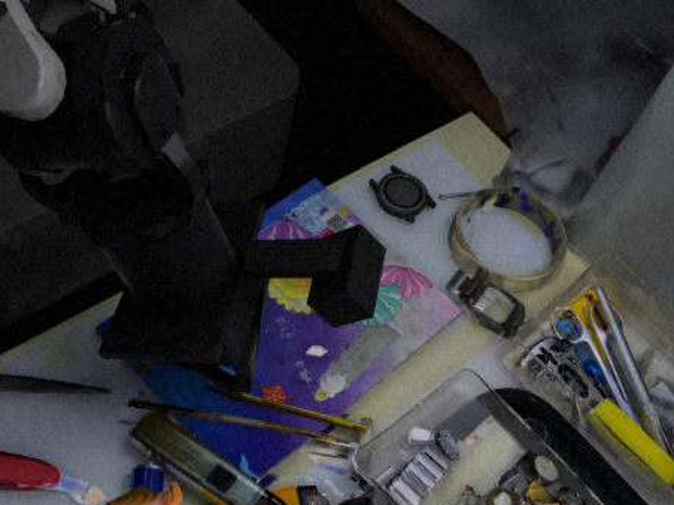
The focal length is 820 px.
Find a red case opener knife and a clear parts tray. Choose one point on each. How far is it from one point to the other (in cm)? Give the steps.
Red case opener knife: pixel (23, 477), depth ≈ 49.7 cm
Clear parts tray: pixel (503, 435), depth ≈ 54.0 cm
Offset across the image ≈ 30.4 cm
Depth offset = 54.0 − 49.7 = 4.3 cm
Total distance = √(offset across the image² + depth offset²) = √(30.4² + 4.3²) = 30.7 cm
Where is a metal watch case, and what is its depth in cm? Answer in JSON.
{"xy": [468, 292], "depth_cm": 60.4}
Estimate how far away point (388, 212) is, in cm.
64.2
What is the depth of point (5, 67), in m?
0.305
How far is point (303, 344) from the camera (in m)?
0.567
